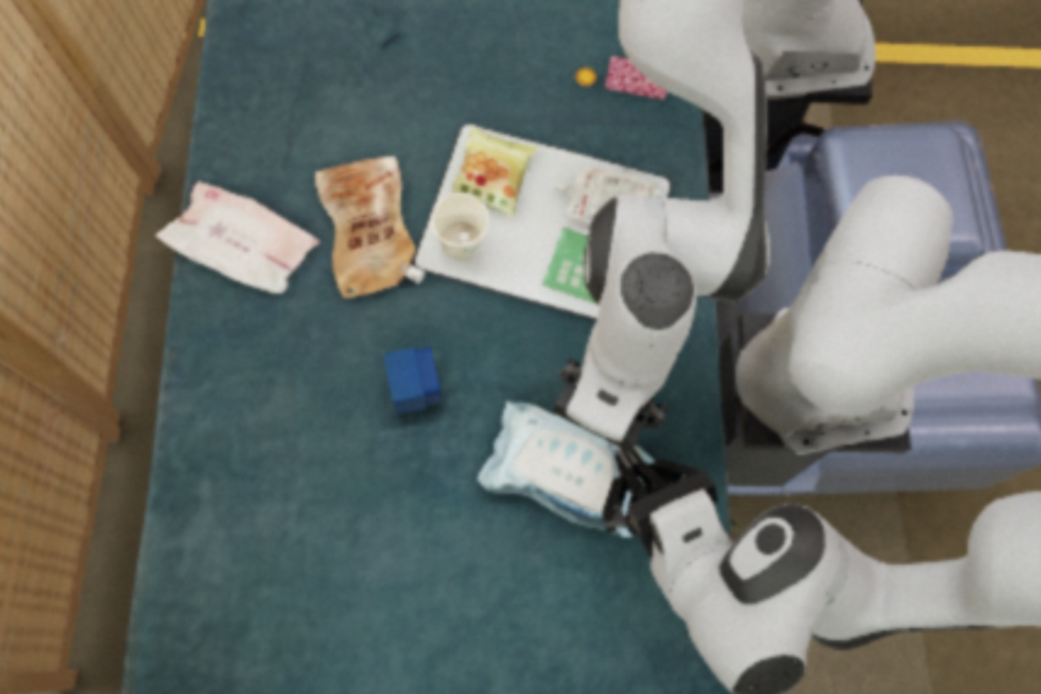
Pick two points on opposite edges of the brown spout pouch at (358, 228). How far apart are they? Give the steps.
Physical size ≈ 8.8 cm
Edges: (335, 233), (400, 219)
Apparent size = sqrt((400 - 335)^2 + (233 - 219)^2) = 66 px
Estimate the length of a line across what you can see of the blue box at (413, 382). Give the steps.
Physical size ≈ 7.8 cm
Edges: (406, 349), (419, 410)
Apparent size = sqrt((419 - 406)^2 + (410 - 349)^2) = 62 px
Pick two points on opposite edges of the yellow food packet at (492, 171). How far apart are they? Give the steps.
Physical size ≈ 8.6 cm
Edges: (462, 161), (522, 181)
Apparent size = sqrt((522 - 462)^2 + (181 - 161)^2) = 63 px
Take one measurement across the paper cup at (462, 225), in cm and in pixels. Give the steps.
Physical size ≈ 8.2 cm
Edges: (447, 195), (476, 252)
Apparent size = sqrt((476 - 447)^2 + (252 - 195)^2) = 64 px
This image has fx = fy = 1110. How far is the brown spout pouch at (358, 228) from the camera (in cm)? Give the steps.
Depth = focal length * physical size / apparent size = 1110 * 8.8 / 66 = 148.0 cm
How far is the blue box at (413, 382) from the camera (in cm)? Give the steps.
Depth = focal length * physical size / apparent size = 1110 * 7.8 / 62 = 139.6 cm
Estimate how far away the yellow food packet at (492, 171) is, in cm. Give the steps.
Depth = focal length * physical size / apparent size = 1110 * 8.6 / 63 = 151.5 cm
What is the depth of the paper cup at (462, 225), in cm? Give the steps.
Depth = focal length * physical size / apparent size = 1110 * 8.2 / 64 = 142.2 cm
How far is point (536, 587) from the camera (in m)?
1.312
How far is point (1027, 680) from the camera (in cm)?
200.0
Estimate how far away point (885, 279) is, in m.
1.047
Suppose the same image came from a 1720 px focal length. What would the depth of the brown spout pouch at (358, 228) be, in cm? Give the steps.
Depth = focal length * physical size / apparent size = 1720 * 8.8 / 66 = 229.3 cm
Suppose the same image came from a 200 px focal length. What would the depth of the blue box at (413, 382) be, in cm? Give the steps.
Depth = focal length * physical size / apparent size = 200 * 7.8 / 62 = 25.2 cm
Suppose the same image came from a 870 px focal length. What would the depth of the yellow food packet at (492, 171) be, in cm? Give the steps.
Depth = focal length * physical size / apparent size = 870 * 8.6 / 63 = 118.8 cm
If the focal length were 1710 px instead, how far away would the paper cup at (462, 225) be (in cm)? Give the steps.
Depth = focal length * physical size / apparent size = 1710 * 8.2 / 64 = 219.1 cm
